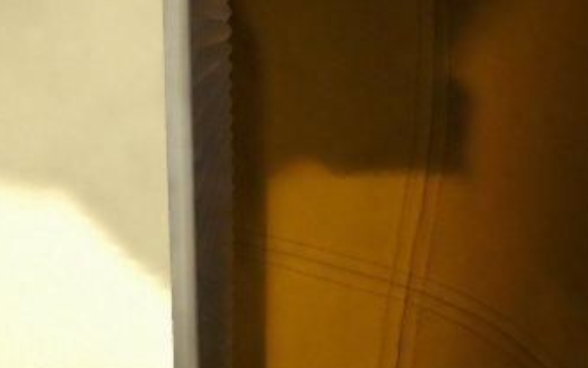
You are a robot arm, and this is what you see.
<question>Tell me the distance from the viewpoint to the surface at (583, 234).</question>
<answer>Depth: 0.216 m.</answer>
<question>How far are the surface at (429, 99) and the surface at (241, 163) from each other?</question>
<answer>It's about 0.087 m.</answer>
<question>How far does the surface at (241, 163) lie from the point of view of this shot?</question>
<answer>I'd say 0.317 m.</answer>
